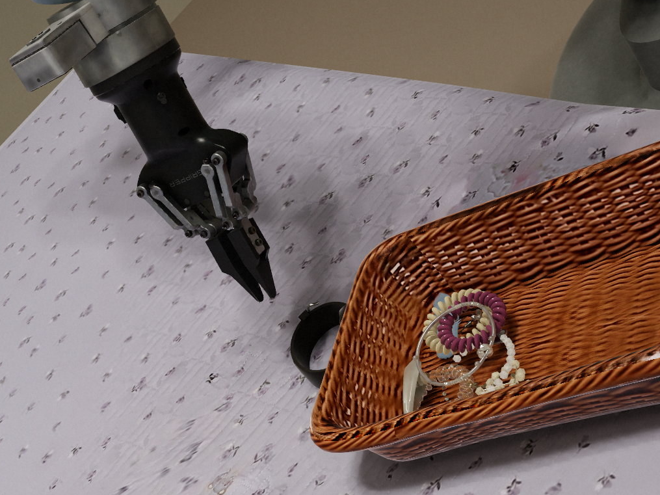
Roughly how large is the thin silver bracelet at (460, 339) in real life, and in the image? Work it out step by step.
Actual size ~ 6.3 cm
Endpoints: (422, 376), (489, 312)
Apparent size = sqrt((489 - 422)**2 + (376 - 312)**2) = 93 px
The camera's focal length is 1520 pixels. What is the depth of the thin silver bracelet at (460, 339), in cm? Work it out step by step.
Depth = focal length * actual size / apparent size = 1520 * 6.3 / 93 = 103.0 cm
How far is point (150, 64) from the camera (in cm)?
103.9
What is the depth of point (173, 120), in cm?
105.9
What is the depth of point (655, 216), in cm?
98.8
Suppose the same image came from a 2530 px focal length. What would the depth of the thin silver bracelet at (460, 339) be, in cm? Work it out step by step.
Depth = focal length * actual size / apparent size = 2530 * 6.3 / 93 = 171.4 cm
